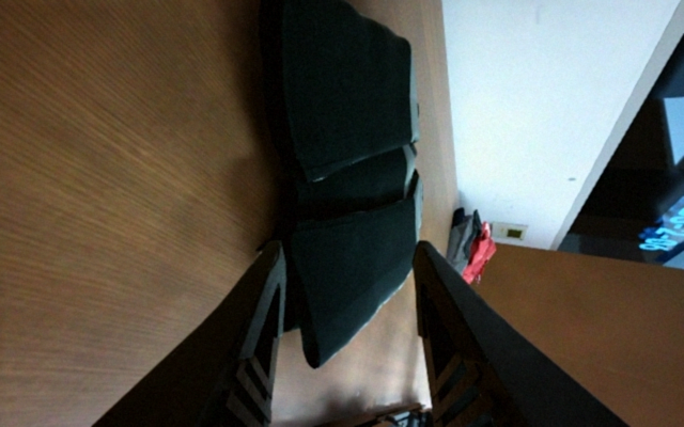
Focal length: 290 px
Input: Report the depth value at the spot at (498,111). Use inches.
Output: about 29.7 inches
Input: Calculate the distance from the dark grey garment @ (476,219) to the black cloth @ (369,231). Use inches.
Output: about 37.7 inches
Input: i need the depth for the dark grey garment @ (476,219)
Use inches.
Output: about 42.1 inches
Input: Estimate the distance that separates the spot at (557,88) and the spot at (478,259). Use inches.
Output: about 23.2 inches
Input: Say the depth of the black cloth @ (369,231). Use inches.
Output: about 9.3 inches
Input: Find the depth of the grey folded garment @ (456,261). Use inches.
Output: about 39.3 inches
